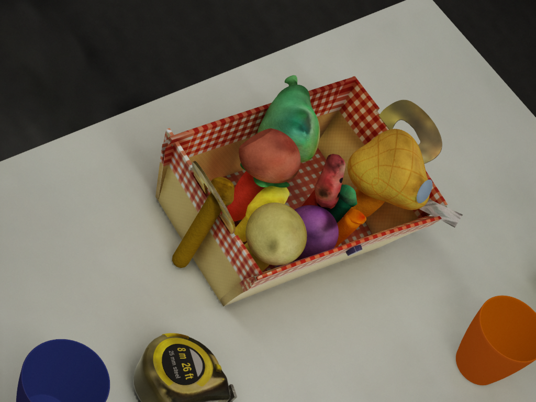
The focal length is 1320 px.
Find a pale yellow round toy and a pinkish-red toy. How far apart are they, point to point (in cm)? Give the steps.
Pale yellow round toy: pixel (270, 244), depth ≈ 123.1 cm
Pinkish-red toy: pixel (326, 185), depth ≈ 130.4 cm
Offset in the image plane ≈ 7.9 cm
Depth offset = 130.4 − 123.1 = 7.3 cm
Distance = √(offset in the image plane² + depth offset²) = √(7.9² + 7.3²) = 10.8 cm
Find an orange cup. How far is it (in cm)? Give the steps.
Position in the image: (496, 337)
Opposite edges: (481, 385), (522, 301)
Size in the image = √((522 − 481)² + (385 − 301)²) = 93 px
True size ≈ 9.8 cm
Depth = focal length × true size ÷ size in the image = 1320 × 9.8 ÷ 93 = 139.1 cm
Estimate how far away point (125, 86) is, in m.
2.47
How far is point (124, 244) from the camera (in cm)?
132.1
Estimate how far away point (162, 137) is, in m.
1.42
